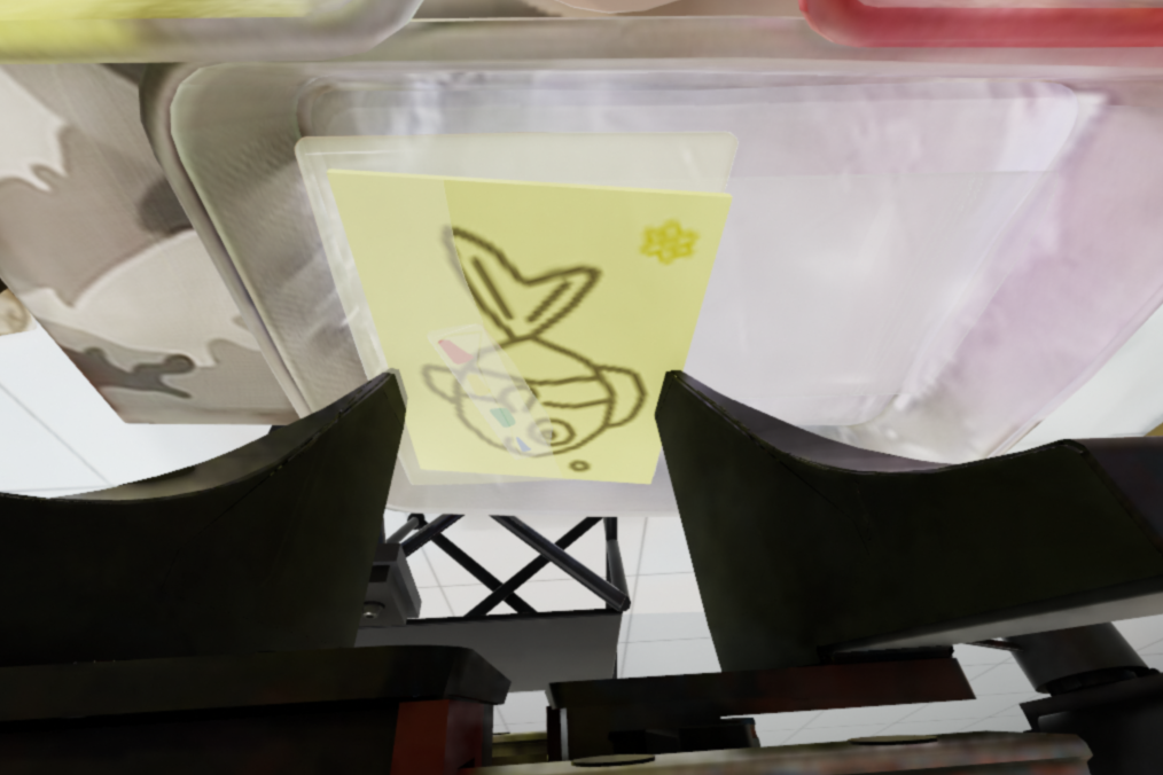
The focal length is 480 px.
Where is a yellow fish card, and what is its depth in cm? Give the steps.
Location: (586, 260)
Endpoints: (342, 309), (701, 307)
Size in the image = √((701 − 342)² + (309 − 307)²) = 359 px
Physical size ≈ 9.0 cm
Distance from the camera = focal length × physical size ÷ size in the image = 480 × 9.0 ÷ 359 = 12.0 cm
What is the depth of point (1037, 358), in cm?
16.1
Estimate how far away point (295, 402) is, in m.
0.17
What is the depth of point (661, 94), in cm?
13.7
